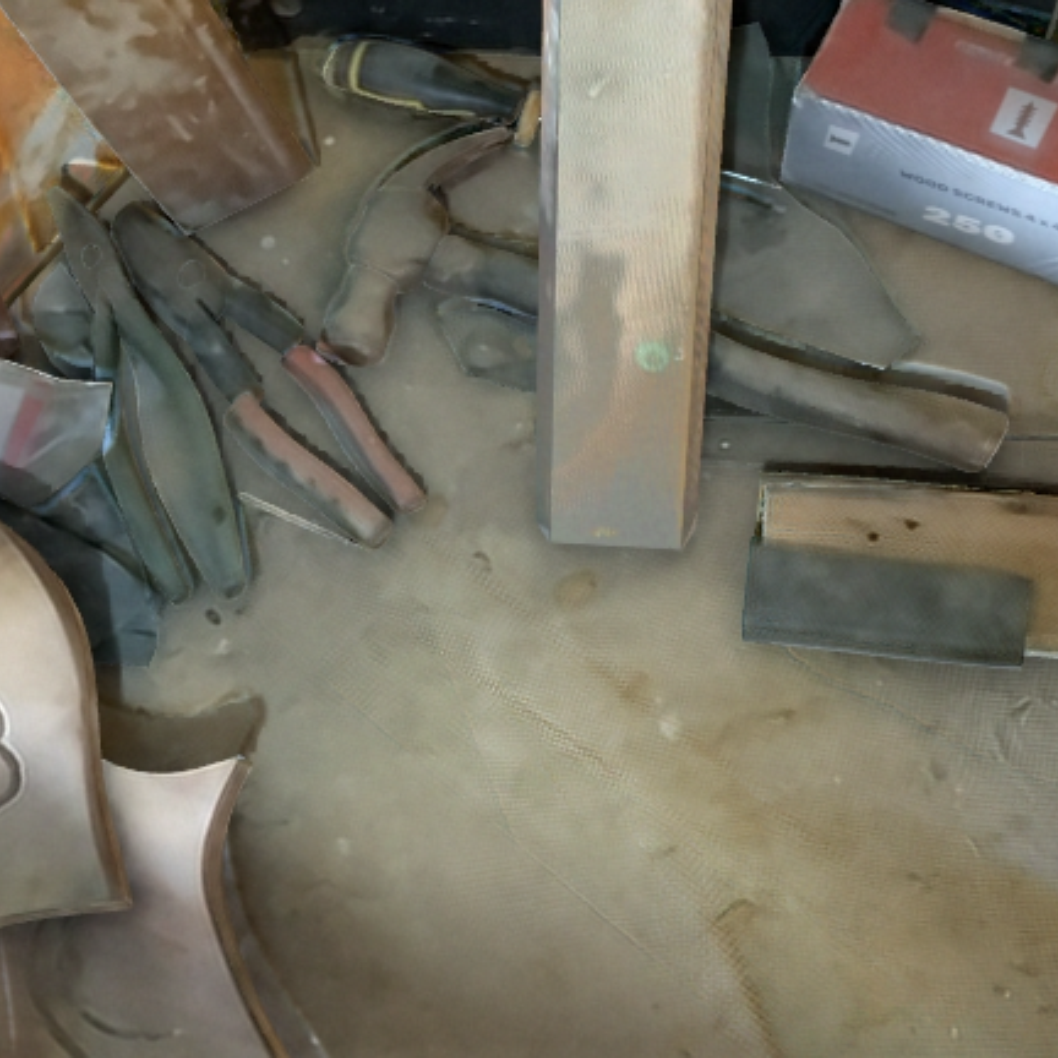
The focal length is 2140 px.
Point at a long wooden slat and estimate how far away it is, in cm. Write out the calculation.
Location: (598, 214)
Endpoints: (538, 266), (712, 275)
Apparent size = sqrt((712 - 538)^2 + (275 - 266)^2) = 174 px
Physical size: about 7.0 cm
Depth = focal length * physical size / apparent size = 2140 * 7.0 / 174 = 86.1 cm
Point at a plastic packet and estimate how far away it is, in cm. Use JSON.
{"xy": [33, 420], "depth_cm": 97.2}
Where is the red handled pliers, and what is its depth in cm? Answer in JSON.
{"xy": [160, 251], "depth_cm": 101.6}
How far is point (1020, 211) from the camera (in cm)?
93.4
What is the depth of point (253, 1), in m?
1.033
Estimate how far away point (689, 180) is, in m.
0.840
